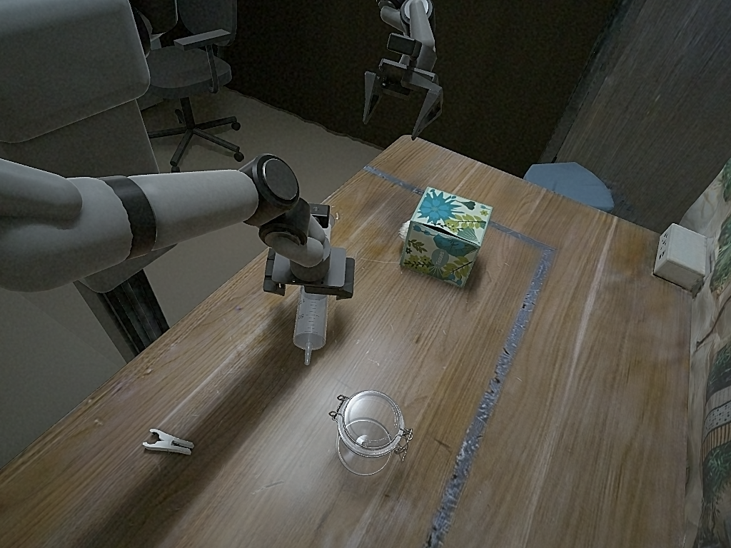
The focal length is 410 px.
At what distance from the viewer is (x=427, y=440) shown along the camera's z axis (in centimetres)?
55.4

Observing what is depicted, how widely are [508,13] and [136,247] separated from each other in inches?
82.02

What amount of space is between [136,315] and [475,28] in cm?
194.5

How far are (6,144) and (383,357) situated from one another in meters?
0.541

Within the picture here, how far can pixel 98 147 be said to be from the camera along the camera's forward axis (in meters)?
0.527

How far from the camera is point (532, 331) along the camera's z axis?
697 millimetres

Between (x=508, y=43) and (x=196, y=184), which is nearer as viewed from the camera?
(x=196, y=184)

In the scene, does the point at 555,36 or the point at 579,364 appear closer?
the point at 579,364

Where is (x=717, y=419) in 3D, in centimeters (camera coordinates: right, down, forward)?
(45.6, 18.9, 52.6)

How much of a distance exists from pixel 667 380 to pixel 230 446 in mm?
681

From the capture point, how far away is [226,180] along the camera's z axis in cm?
37.6

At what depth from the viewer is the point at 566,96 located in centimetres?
192.9

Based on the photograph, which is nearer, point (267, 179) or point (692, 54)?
point (267, 179)

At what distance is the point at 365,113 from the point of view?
704 millimetres

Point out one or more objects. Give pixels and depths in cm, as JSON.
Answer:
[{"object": "clear syringe", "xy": [313, 310], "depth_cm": 62.1}, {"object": "white socket box", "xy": [684, 270], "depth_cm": 78.4}, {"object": "white clothespin", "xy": [168, 443], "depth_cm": 50.7}, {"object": "clear jar", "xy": [372, 417], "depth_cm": 47.7}, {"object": "green floral tissue box", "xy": [430, 240], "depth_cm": 69.8}]

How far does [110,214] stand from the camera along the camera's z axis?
0.277m

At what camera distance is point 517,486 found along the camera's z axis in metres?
0.526

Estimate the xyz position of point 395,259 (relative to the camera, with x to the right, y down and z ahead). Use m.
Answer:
(0.057, -0.028, 0.781)
